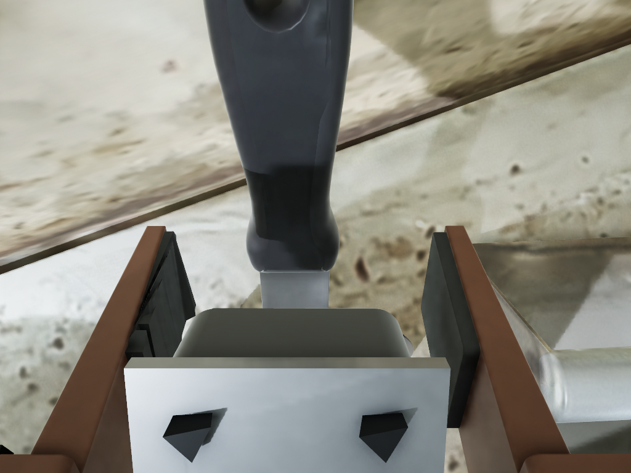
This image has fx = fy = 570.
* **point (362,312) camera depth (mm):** 63
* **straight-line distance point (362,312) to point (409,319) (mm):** 269
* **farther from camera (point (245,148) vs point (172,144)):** point (172,144)
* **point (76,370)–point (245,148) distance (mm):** 71
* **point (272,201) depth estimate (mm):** 162
